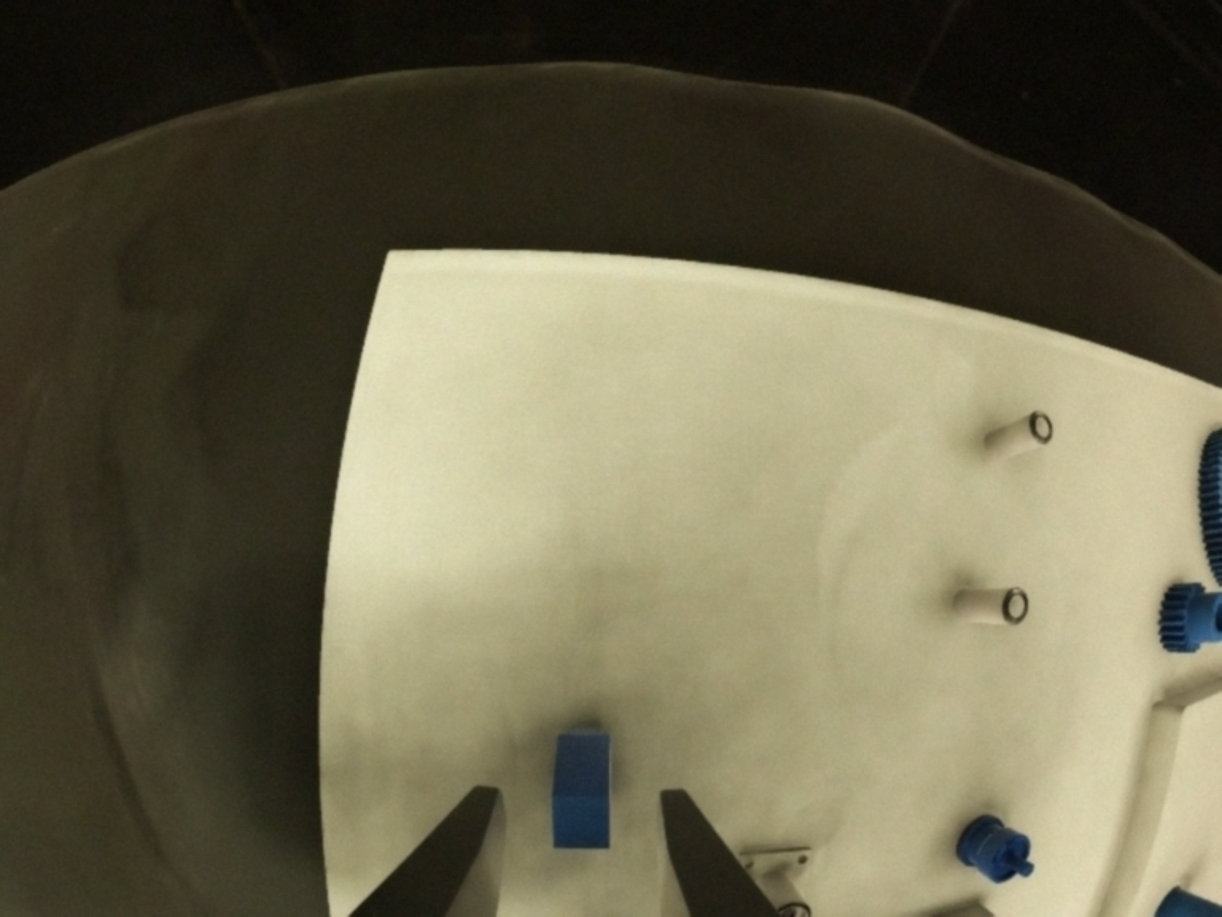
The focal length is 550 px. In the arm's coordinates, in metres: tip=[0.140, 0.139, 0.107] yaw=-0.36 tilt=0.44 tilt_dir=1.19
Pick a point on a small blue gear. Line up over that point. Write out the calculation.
Small blue gear: at (1190, 612)
Going straight down, the gripper lands at: (585, 766)
Gap right in the picture ~ 0.176 m
Gap up in the picture ~ 0.014 m
Picture right, in the arm's axes = (cos(yaw), sin(yaw)) = (cos(-0.36), sin(-0.36)) = (0.936, -0.352)
Picture up, in the arm's axes = (-sin(yaw), cos(yaw)) = (0.352, 0.936)
Move = gap right * picture right + gap up * picture up = 0.176 * (0.936, -0.352) + 0.014 * (0.352, 0.936) = (0.170, -0.049) m
Goal = tip + move = (0.140, 0.139) + (0.170, -0.049) = (0.310, 0.090) m
Length of the move = sqrt(0.170**2 + (-0.049)**2) = 0.177 m
Lined up before moving (within 0.02 m)? 0.177 >= 0.02, so no
